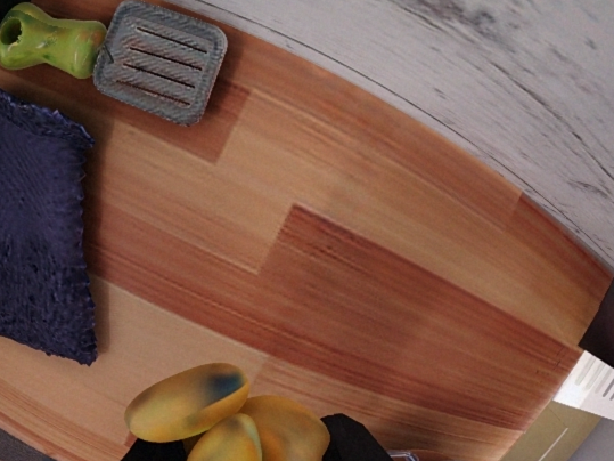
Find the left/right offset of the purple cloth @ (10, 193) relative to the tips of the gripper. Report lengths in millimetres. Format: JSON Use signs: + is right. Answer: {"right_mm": -99}
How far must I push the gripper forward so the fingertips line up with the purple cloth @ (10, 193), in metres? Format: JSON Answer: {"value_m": 0.051}
